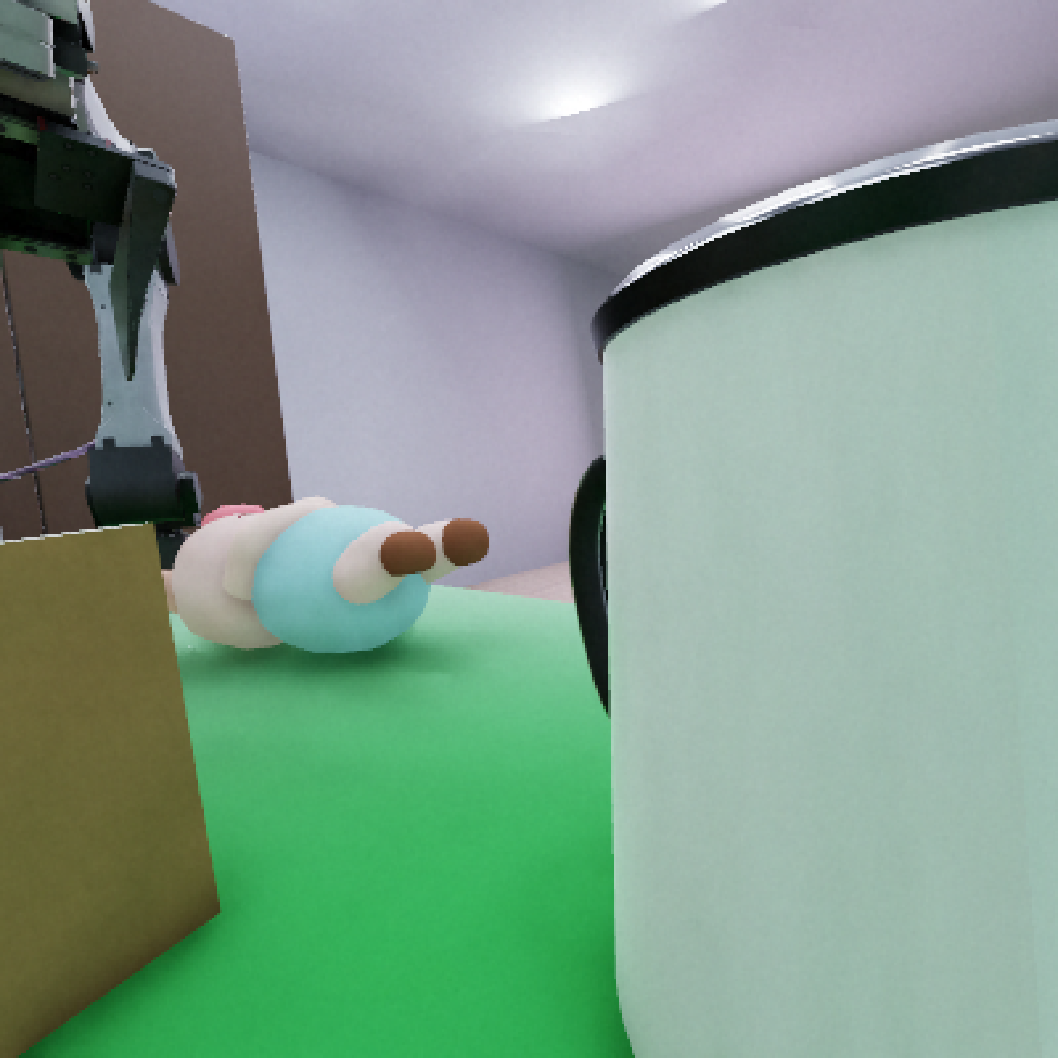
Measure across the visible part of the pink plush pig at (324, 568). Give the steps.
Physical span ≈ 9.3 cm
Endpoints: (319, 653), (329, 499)
Apparent span = sqrt((329 - 319)^2 + (653 - 499)^2) = 154 px
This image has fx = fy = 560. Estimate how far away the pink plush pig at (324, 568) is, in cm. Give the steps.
Depth = focal length * physical span / apparent span = 560 * 9.3 / 154 = 33.8 cm
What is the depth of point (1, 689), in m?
0.096
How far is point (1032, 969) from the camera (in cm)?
4.9
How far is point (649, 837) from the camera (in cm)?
7.5
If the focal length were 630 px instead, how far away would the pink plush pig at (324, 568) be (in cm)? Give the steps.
Depth = focal length * physical span / apparent span = 630 * 9.3 / 154 = 38.0 cm
